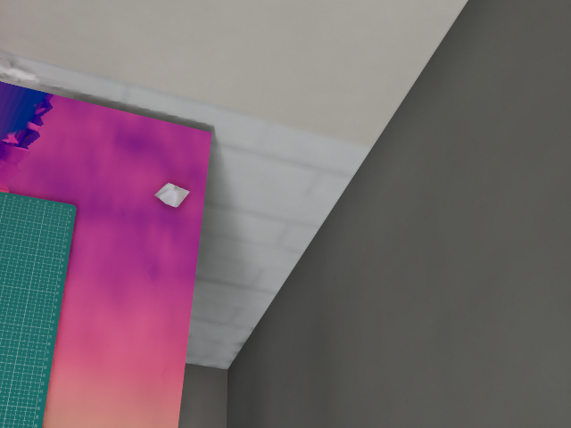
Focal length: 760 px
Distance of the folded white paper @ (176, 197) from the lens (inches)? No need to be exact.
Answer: The camera is 42in from the folded white paper @ (176, 197).
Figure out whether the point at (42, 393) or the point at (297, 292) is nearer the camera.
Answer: That would be the point at (42, 393).
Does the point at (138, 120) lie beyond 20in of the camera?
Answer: Yes.
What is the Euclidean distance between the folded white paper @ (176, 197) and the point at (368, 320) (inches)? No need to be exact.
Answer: Roughly 14in in a straight line.
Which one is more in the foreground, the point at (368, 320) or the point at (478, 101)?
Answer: The point at (478, 101).
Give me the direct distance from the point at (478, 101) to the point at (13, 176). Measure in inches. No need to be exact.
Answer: About 24in, straight-line.
